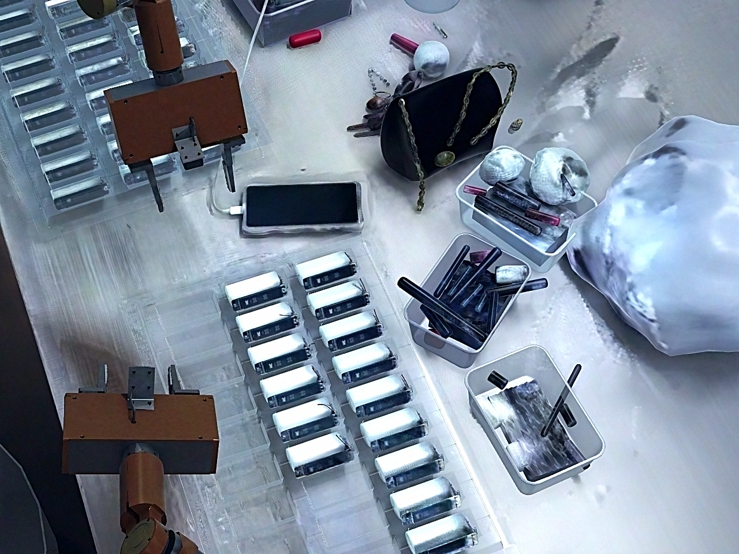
| nearer item, the point at (150, 400) vs the black pouch @ (417, 149) | point at (150, 400) |
| the point at (220, 103) camera range (meters) | 1.51 |
| the white rounded block @ (253, 286) z distance from camera (meters) | 1.59 |
| shallower of the point at (22, 329) and the clear box @ (550, 379) | clear box @ (550, 379) |
| measured depth of the point at (63, 6) (meters) | 1.80 |
| depth excess of the point at (490, 204) over the point at (189, 445) (meters) | 0.38 |
